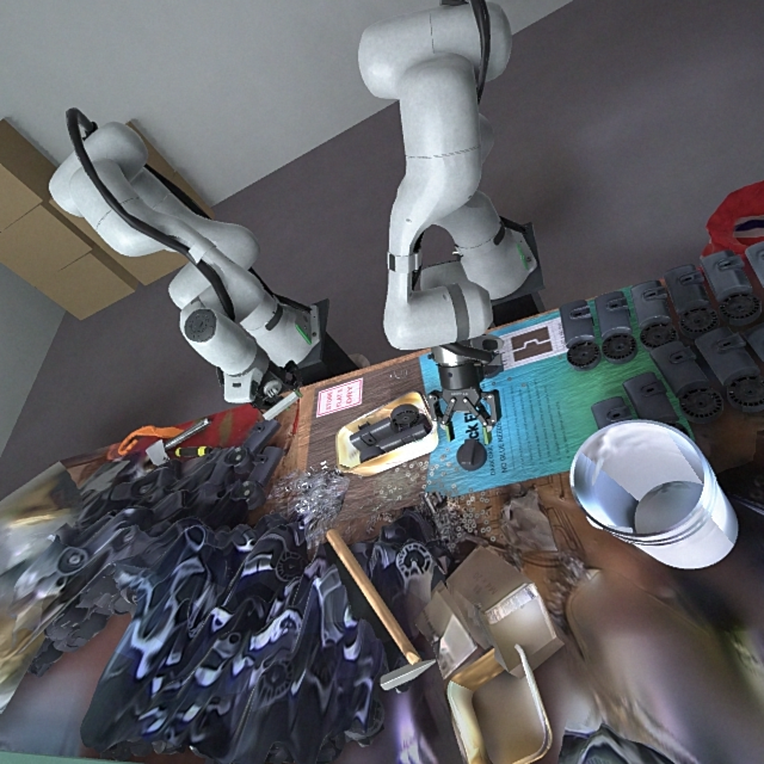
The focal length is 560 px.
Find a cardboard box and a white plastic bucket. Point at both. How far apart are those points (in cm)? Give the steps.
Cardboard box: pixel (450, 626), depth ≈ 89.5 cm
White plastic bucket: pixel (671, 523), depth ≈ 88.2 cm
Gap in the image plane ≈ 38.5 cm
Depth gap = 89.5 - 88.2 = 1.3 cm
Total distance = √(gap in the image plane² + depth gap²) = √(38.5² + 1.3²) = 38.5 cm
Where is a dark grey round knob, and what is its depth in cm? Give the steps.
Location: (469, 456)
Edge pixels: (460, 465), (482, 444)
Apparent size = √((482 - 460)² + (465 - 444)²) = 30 px
True size ≈ 6.1 cm
Distance = focal length × true size / apparent size = 560 × 6.1 / 30 = 113.9 cm
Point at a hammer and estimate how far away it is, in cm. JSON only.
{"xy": [417, 669], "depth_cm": 86.4}
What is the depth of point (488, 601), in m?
0.855
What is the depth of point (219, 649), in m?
1.096
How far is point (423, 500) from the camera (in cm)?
112.4
